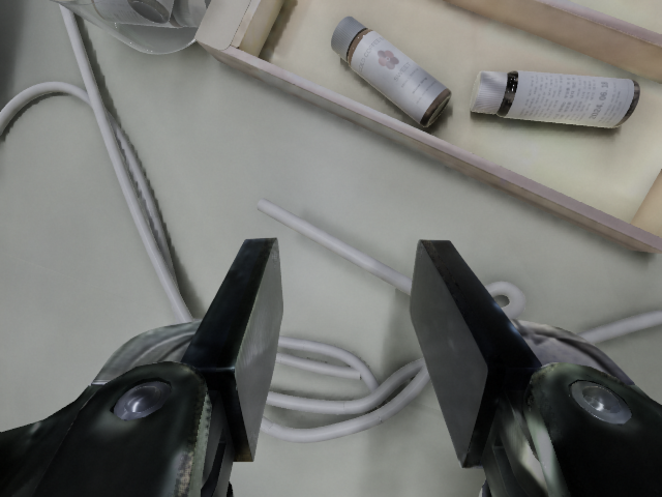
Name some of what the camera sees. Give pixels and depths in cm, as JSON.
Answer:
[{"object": "white cables", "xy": [125, 183], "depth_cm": 22.8}, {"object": "small bottle", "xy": [599, 94], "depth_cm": 16.6}]

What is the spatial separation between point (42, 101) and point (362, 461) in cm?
36.3

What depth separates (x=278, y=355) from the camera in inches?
8.49

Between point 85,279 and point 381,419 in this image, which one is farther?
point 85,279

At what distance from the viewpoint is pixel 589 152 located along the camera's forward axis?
188mm

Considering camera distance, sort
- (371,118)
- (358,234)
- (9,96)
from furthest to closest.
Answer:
(9,96), (358,234), (371,118)

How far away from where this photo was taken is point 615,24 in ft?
0.539

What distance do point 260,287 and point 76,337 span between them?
0.279 m

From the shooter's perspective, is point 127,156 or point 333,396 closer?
point 333,396

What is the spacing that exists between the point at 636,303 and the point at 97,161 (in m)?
0.373

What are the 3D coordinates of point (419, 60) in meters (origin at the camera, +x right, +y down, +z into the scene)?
(0.056, -0.119, 0.207)

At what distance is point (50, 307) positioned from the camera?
0.849 feet

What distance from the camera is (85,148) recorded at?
25.5 cm

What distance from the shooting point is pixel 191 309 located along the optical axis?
0.236 meters

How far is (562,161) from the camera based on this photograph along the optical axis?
0.627 ft

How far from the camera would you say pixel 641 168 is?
184 millimetres

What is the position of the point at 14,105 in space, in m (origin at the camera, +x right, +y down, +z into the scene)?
(-0.251, -0.114, 0.259)

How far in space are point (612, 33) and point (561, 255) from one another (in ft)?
0.384
